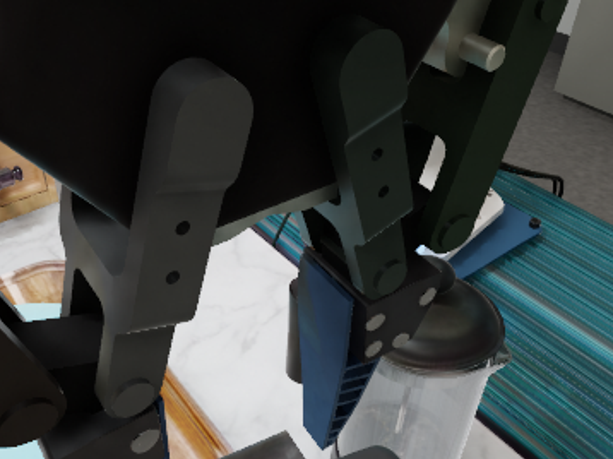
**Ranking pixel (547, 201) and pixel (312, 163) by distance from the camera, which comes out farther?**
pixel (547, 201)

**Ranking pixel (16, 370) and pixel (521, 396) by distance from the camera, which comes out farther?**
pixel (521, 396)

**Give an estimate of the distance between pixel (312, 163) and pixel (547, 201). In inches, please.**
33.9 in

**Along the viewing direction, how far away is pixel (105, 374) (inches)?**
4.4 in

